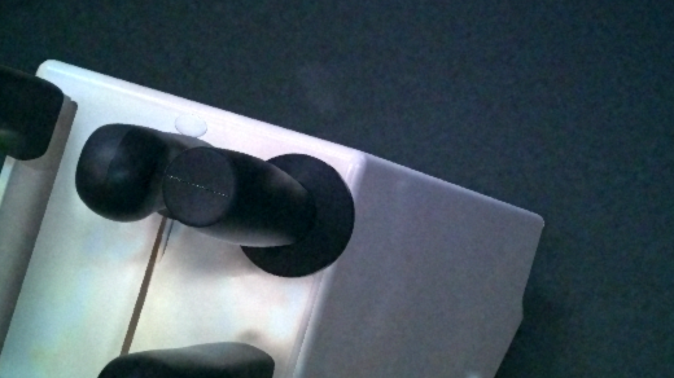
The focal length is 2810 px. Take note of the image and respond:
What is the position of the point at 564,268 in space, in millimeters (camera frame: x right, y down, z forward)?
(54, 19, 672)

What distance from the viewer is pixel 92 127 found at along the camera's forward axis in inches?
21.35

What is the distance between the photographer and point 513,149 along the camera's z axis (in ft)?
2.280

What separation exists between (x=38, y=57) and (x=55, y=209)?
0.627 feet

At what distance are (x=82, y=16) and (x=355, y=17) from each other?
0.072 meters

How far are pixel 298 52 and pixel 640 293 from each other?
11.5 centimetres

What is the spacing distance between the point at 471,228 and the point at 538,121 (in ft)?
0.345

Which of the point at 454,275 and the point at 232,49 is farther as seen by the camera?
the point at 232,49

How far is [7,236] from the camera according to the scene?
0.534 meters

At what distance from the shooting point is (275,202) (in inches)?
19.36

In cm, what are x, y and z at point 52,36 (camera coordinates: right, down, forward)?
(-7.4, -4.0, 73.2)

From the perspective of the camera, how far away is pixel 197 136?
0.535 metres

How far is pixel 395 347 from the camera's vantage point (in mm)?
574

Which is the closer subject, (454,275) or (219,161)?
(219,161)

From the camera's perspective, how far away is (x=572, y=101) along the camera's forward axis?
70.2 centimetres

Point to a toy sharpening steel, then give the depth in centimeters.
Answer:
[227, 198], 47.6 centimeters

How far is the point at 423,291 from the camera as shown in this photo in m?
0.581

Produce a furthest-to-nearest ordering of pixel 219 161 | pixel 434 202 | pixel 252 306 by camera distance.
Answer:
pixel 434 202 → pixel 252 306 → pixel 219 161

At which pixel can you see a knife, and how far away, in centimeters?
[117, 174], 48.0 centimeters
